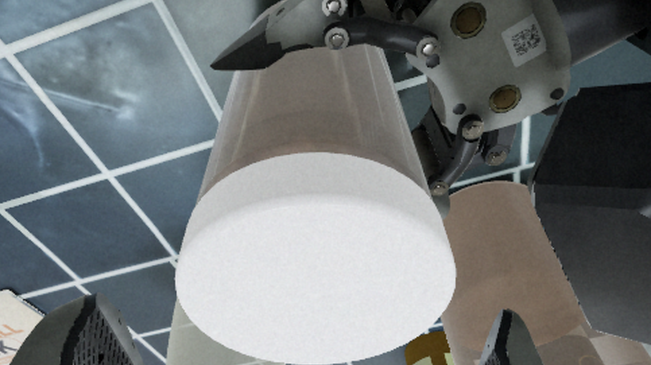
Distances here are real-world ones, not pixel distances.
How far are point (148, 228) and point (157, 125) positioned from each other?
10.3 centimetres

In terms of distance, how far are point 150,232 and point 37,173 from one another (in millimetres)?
92

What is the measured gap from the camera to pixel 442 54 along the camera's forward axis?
162 mm

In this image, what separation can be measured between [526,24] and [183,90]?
200 mm

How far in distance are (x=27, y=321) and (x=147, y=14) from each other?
35.2cm

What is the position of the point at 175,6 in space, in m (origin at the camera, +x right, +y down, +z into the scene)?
(-0.084, -0.099, 0.237)

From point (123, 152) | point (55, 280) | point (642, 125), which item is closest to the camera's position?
point (642, 125)

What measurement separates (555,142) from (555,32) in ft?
0.257

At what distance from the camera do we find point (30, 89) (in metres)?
0.264

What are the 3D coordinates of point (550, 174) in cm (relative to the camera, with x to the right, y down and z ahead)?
(4.8, -0.2, 9.1)

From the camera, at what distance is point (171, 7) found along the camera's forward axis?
9.34 inches

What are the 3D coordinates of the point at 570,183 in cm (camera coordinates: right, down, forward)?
(5.0, 0.0, 8.7)

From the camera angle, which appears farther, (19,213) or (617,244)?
(19,213)

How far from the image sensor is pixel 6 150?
0.955 ft

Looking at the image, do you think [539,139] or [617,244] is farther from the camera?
[539,139]

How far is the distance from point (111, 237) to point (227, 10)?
22.0 cm

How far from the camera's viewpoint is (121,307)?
414mm

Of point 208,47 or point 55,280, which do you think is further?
point 55,280

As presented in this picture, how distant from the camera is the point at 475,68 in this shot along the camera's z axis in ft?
0.545

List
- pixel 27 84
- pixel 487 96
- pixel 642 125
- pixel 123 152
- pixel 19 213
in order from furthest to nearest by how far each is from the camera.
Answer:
pixel 19 213, pixel 123 152, pixel 27 84, pixel 487 96, pixel 642 125

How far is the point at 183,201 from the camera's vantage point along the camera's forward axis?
33.0 centimetres

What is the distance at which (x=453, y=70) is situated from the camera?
0.166 m

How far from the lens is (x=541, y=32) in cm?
15.8
